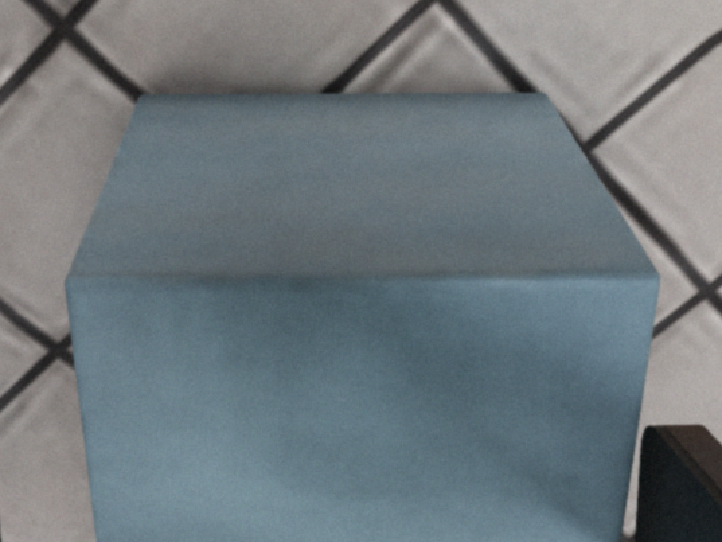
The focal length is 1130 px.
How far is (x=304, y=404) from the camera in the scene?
0.136m

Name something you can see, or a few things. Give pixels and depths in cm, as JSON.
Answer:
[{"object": "blue cube", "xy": [374, 492], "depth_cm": 14.3}]

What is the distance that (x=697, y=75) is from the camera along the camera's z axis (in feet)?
0.632

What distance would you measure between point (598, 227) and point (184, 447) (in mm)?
59

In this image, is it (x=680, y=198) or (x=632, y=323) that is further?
(x=680, y=198)

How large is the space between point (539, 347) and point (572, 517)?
0.027m

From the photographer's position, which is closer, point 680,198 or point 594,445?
point 594,445

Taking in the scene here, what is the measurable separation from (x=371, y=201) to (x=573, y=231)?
2.7cm

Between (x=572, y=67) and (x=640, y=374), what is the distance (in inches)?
2.82

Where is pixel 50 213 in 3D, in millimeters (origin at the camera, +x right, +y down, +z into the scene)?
(-55, -10, 198)

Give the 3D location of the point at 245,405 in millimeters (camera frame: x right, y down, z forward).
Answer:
(-14, 16, 136)

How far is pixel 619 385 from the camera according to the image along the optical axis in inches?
5.41

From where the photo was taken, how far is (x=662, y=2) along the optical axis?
18.7cm

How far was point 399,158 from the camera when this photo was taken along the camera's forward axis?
0.537ft

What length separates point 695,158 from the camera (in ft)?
0.654

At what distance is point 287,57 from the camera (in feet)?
0.616

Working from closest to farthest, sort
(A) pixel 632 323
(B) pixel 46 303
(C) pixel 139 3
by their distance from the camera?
(A) pixel 632 323
(C) pixel 139 3
(B) pixel 46 303

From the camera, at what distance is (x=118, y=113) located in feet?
0.626
